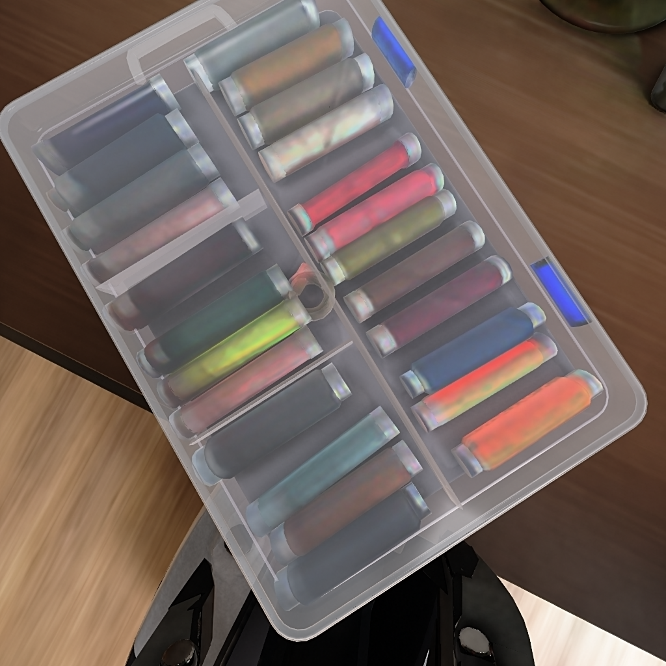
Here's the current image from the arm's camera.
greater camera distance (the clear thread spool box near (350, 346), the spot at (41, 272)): the spot at (41, 272)
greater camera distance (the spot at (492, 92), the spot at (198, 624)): the spot at (492, 92)
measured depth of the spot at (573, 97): 164 millimetres
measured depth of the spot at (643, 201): 160 millimetres
